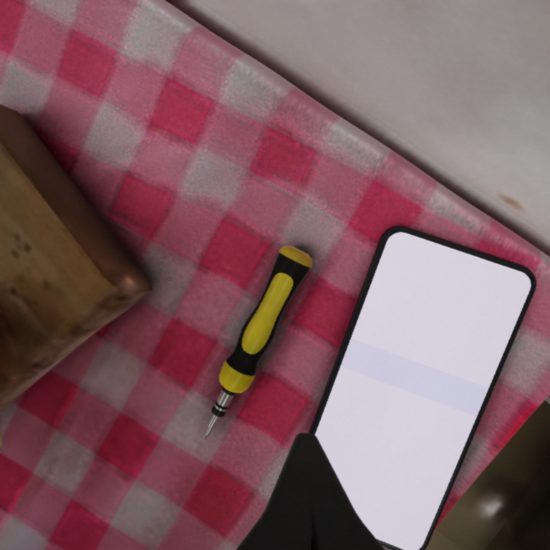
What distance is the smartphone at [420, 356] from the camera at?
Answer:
8.3 inches
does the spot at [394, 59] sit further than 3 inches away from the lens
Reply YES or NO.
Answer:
YES
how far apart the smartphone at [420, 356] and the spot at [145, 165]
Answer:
7.0 inches
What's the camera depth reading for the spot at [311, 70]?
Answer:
8.0 inches
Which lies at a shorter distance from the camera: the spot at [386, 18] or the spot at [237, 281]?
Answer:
the spot at [386, 18]
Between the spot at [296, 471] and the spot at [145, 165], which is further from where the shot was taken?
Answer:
the spot at [145, 165]
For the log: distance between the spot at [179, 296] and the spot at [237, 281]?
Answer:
1.4 inches
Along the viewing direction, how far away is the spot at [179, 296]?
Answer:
9.1 inches
